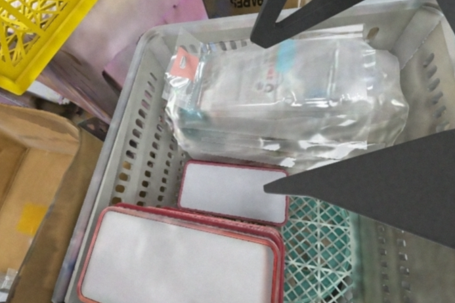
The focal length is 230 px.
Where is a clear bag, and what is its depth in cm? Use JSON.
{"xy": [297, 71], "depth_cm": 22.5}
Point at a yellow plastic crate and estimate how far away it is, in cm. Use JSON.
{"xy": [51, 39], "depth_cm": 20.9}
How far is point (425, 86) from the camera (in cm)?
21.8
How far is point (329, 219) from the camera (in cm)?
36.6
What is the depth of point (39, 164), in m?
0.44
